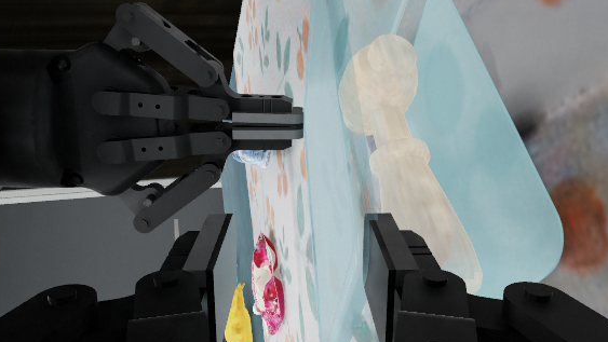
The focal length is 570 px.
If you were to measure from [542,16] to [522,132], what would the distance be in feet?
0.114

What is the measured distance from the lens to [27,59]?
0.285 metres

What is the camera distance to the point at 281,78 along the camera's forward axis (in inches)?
20.12

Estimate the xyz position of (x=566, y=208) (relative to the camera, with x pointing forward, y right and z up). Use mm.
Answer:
(159, 73, -11)

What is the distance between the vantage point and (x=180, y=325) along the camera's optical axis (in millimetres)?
88

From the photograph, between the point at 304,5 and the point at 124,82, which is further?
the point at 304,5

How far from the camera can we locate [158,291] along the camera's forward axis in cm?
10.8

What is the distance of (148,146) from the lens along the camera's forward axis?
0.296 meters

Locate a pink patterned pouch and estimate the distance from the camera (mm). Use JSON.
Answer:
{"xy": [265, 263], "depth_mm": 590}

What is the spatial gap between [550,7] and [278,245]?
1.484 ft

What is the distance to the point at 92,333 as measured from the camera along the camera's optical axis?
104 millimetres

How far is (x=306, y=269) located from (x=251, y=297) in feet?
1.266

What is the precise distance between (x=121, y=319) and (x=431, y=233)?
0.115m

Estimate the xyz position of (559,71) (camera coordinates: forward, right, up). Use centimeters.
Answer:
(15.8, 7.1, 2.8)

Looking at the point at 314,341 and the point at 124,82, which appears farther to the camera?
the point at 314,341

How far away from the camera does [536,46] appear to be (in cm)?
16.7

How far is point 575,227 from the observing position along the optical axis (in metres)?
0.156

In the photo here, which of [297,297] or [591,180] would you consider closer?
[591,180]
